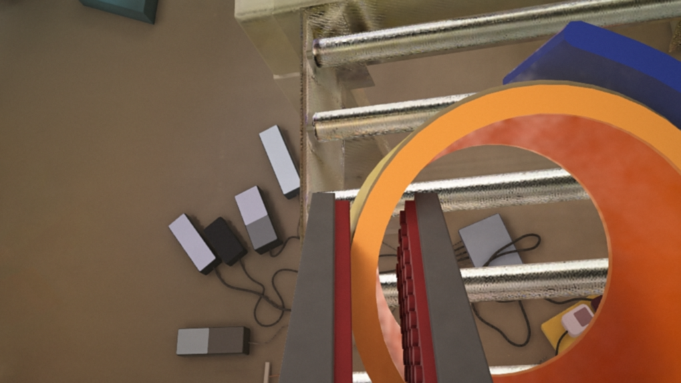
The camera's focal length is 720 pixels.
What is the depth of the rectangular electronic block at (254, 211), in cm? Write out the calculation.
Physical size: about 12.1 cm
Edge pixels: (246, 190), (269, 248)
Apparent size = sqrt((269 - 246)^2 + (248 - 190)^2) = 62 px
Distance = focal length * physical size / apparent size = 720 * 12.1 / 62 = 140.5 cm
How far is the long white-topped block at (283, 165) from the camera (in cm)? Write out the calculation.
Physical size: about 14.5 cm
Edge pixels: (268, 128), (296, 196)
Apparent size = sqrt((296 - 268)^2 + (196 - 128)^2) = 74 px
Distance = focal length * physical size / apparent size = 720 * 14.5 / 74 = 141.1 cm
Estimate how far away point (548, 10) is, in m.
0.56
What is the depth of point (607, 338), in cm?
18.3
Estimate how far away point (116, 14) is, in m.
1.59
